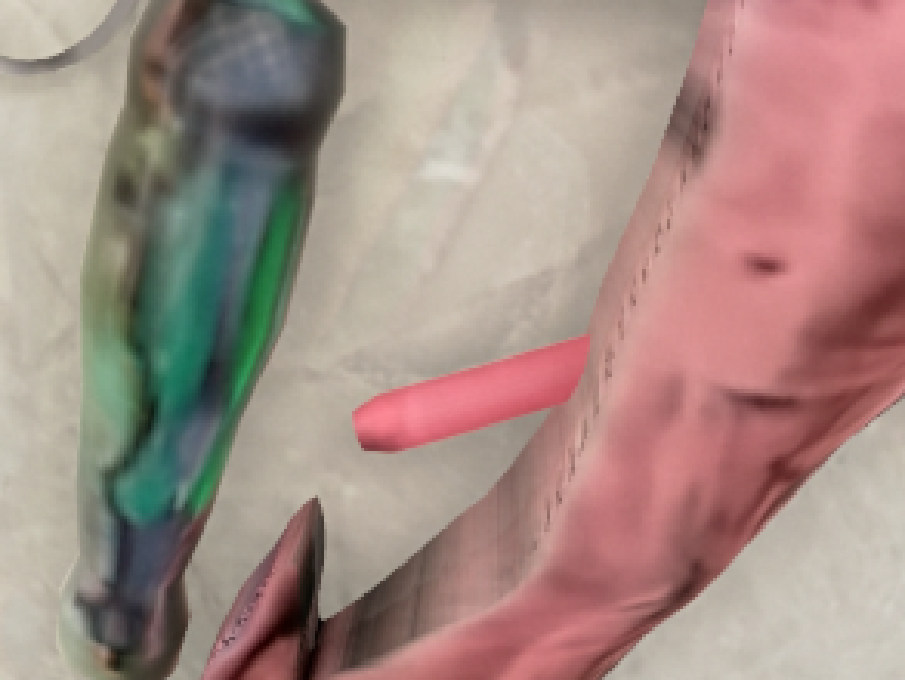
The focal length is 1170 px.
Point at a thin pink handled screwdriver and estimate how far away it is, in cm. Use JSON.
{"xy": [545, 369], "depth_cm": 17.9}
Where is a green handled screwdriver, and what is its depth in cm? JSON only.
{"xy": [196, 316], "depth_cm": 15.7}
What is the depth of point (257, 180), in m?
0.16
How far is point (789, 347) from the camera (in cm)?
15.5
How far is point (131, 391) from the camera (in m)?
0.16
